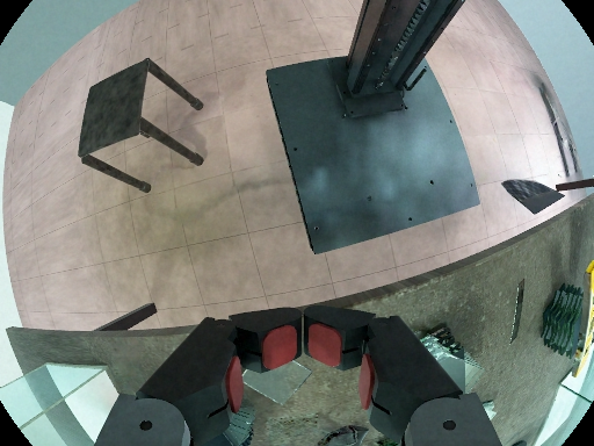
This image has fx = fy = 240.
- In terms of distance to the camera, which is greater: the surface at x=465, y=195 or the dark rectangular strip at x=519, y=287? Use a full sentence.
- Comparing the dark rectangular strip at x=519, y=287 and the surface at x=465, y=195, the more distant object is the surface at x=465, y=195.
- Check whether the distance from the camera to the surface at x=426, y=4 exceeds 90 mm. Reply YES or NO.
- YES.
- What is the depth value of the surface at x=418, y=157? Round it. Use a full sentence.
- The range from the camera to the surface at x=418, y=157 is 56 cm.
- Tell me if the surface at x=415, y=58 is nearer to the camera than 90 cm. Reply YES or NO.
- YES.
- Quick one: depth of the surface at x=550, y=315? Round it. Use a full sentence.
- From where the picture was taken, the surface at x=550, y=315 is about 21 cm away.
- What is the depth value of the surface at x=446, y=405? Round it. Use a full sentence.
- The camera is separated from the surface at x=446, y=405 by 7 cm.
